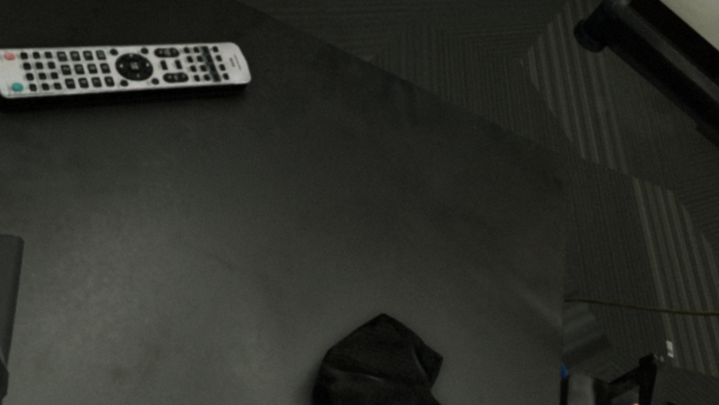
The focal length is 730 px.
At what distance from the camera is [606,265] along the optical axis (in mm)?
1988

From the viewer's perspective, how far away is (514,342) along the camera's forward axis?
66.7 cm

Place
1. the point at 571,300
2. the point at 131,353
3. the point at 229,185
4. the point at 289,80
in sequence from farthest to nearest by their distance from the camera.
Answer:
the point at 571,300, the point at 289,80, the point at 229,185, the point at 131,353

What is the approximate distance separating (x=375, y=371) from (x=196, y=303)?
149mm

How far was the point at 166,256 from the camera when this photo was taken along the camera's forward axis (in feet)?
1.926

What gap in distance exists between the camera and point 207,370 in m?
0.552

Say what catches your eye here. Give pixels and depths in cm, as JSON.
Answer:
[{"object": "black cloth bag", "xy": [387, 388], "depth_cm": 56.8}, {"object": "remote control", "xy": [196, 62], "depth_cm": 66.7}]

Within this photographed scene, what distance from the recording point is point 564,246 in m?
0.755

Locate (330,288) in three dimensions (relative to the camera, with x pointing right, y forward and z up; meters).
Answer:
(-0.024, 0.625, -0.073)

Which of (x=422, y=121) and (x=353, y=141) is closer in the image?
(x=353, y=141)

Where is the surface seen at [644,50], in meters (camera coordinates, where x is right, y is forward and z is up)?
(0.233, 0.577, 0.125)

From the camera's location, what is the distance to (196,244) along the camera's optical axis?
60.2 cm

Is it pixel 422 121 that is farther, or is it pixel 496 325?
pixel 422 121

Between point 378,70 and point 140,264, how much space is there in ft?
1.103

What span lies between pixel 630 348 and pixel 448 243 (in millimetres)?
1371

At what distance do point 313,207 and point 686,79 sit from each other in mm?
337

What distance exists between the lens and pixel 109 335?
54.0 centimetres

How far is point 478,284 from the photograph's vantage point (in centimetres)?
68.6
